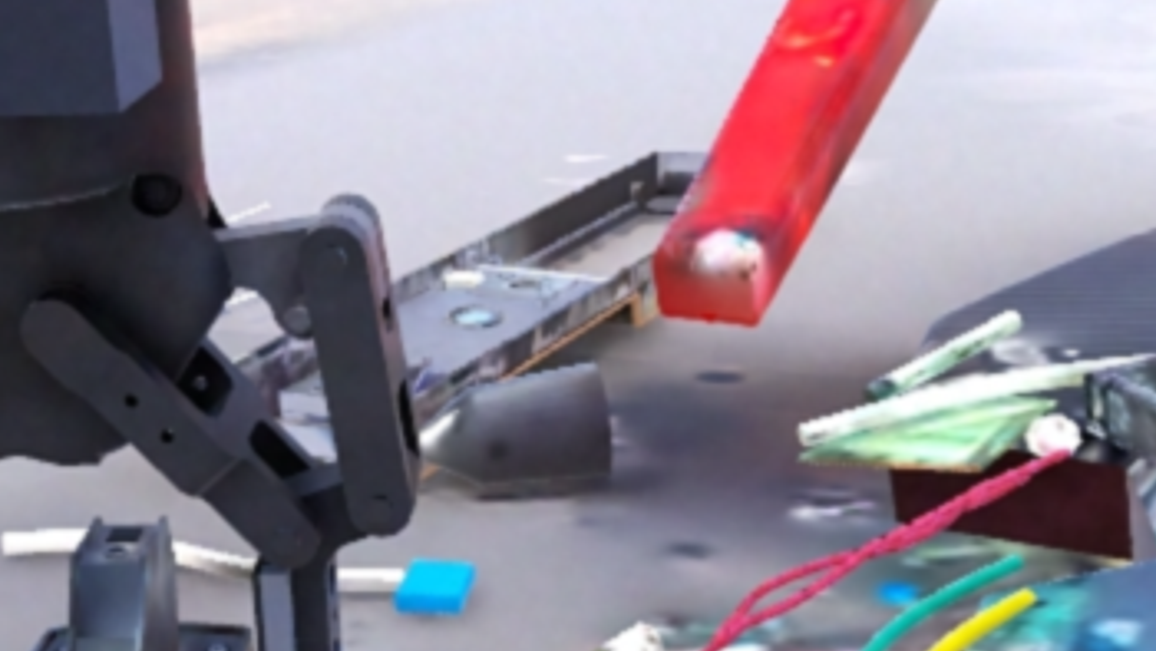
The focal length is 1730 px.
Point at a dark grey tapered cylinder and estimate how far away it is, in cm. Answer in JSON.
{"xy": [553, 441], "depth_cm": 49.4}
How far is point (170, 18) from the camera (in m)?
0.291
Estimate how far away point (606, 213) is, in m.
0.771
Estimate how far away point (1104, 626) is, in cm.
32.3
